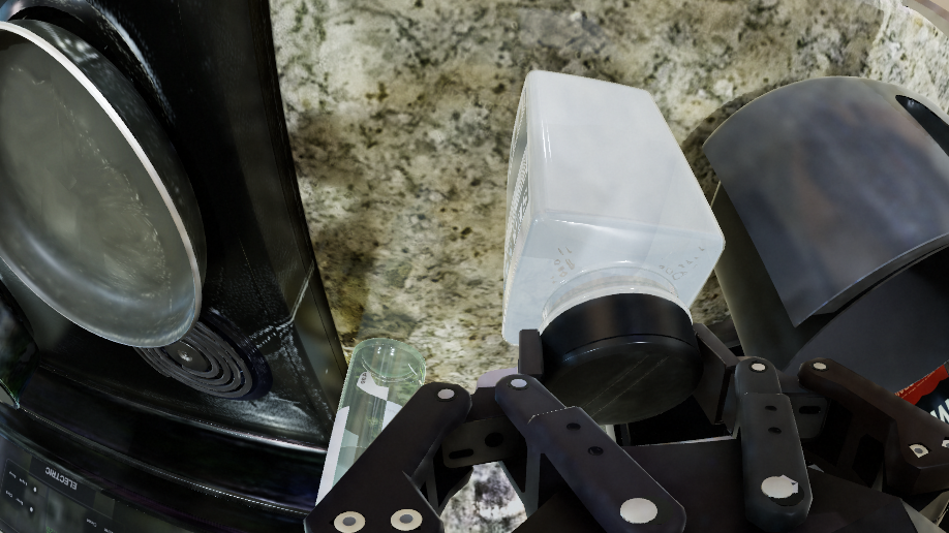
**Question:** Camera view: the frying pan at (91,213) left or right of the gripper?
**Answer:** I'm going with left.

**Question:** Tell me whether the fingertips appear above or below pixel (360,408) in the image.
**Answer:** The fingertips appear above pixel (360,408) in the image.

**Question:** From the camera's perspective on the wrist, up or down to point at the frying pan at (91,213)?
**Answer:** In the picture, up.

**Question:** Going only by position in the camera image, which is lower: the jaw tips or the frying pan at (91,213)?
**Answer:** In the camera image, the jaw tips appear lower than the frying pan at (91,213).

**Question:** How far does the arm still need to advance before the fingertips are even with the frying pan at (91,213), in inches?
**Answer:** 3.5 in in the pointing direction.

